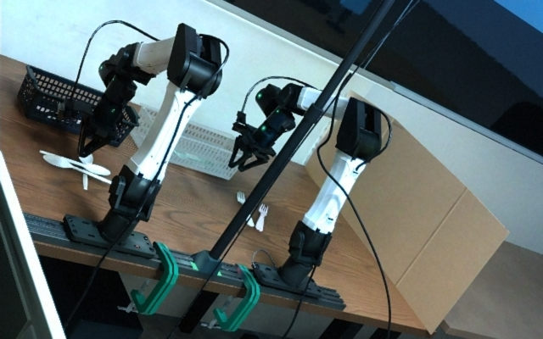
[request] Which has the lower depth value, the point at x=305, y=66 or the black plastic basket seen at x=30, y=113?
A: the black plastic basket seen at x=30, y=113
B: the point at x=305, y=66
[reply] A
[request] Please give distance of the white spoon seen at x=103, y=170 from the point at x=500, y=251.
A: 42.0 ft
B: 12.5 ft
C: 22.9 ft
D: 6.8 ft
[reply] D
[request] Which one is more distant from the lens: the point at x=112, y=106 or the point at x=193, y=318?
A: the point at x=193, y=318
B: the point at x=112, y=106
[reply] A
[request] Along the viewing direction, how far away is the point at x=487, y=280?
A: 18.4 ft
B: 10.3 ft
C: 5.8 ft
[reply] B
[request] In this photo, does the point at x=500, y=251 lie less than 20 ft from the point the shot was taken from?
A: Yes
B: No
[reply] A
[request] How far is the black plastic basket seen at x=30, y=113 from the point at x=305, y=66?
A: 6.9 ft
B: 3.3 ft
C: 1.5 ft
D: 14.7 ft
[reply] B
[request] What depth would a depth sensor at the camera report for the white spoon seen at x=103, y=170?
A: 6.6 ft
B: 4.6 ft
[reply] A
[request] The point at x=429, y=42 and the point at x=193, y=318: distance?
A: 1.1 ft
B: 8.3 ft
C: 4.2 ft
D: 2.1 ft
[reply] C
